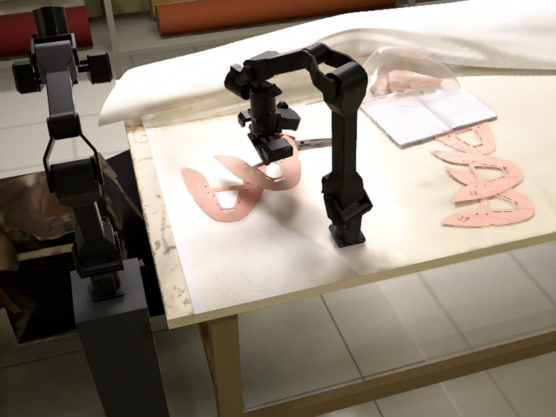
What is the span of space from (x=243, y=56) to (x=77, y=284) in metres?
0.797

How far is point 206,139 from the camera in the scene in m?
1.719

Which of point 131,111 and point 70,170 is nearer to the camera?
point 70,170

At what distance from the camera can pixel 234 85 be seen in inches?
58.07

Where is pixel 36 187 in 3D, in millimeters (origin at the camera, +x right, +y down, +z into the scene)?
(-755, -65, 2078)

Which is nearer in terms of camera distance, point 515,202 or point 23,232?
point 515,202

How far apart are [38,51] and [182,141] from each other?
60.7 centimetres

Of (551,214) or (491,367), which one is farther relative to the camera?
(491,367)

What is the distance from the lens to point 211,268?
1392 mm

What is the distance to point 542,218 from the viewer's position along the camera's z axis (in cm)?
150.9

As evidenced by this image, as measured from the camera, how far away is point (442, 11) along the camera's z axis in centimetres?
194.0

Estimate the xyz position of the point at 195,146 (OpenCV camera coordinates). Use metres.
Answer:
(-0.210, -0.158, 1.697)

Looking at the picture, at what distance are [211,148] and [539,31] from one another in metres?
1.041

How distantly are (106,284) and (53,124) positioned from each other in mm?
390

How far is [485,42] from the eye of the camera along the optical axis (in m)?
1.940

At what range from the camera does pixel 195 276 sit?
4.518 ft

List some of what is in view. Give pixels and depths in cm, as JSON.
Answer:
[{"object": "open notebook", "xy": [465, 109], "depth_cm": 181.0}]

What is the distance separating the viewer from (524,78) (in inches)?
76.43
